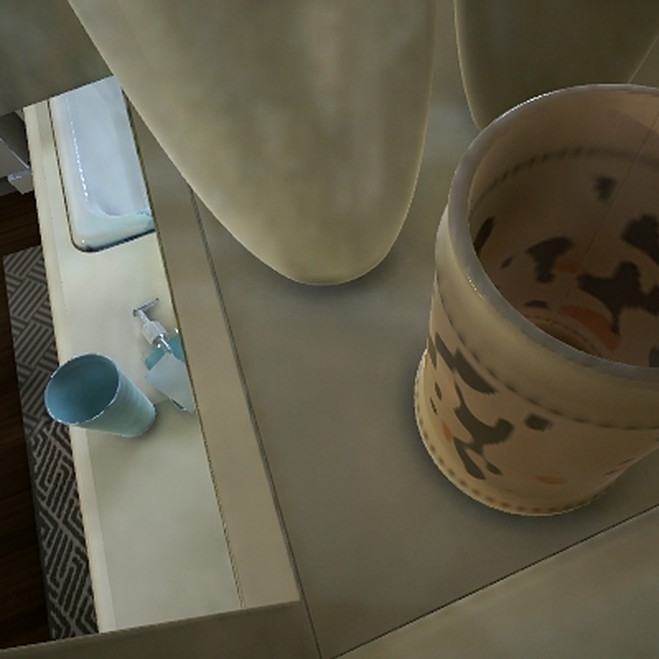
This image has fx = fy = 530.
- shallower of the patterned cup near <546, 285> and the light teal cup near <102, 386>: the patterned cup
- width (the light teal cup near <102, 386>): 87 mm
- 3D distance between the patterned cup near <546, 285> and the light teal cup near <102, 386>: 679 mm
